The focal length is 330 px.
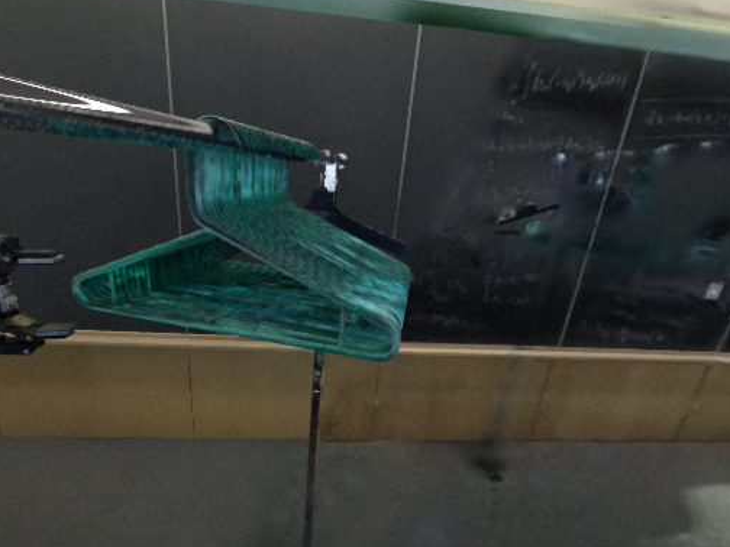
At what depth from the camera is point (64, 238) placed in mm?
1475

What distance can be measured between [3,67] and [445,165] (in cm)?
190.8

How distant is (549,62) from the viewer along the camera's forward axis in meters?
1.54

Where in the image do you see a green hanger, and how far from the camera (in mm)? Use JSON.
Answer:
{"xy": [109, 268], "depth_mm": 380}

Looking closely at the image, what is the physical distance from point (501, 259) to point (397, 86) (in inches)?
39.47

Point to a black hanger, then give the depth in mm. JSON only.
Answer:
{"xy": [325, 211], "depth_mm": 709}

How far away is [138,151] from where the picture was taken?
1412mm

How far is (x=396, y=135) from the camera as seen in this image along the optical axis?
1543mm

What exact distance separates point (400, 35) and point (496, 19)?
41.4 centimetres

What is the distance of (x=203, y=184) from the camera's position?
0.35m

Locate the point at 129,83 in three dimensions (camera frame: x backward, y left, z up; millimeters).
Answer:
(-1332, 991, 800)

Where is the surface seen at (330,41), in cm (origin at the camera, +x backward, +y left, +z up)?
(-139.3, 14.7, 97.9)

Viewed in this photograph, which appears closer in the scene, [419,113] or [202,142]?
[202,142]

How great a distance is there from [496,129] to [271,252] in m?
1.57

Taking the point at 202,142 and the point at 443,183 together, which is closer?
the point at 202,142

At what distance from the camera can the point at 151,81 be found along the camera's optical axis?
1342 mm

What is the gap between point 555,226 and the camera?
178.6cm

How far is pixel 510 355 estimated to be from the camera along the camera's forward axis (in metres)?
1.92

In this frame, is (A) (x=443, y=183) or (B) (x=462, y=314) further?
(B) (x=462, y=314)
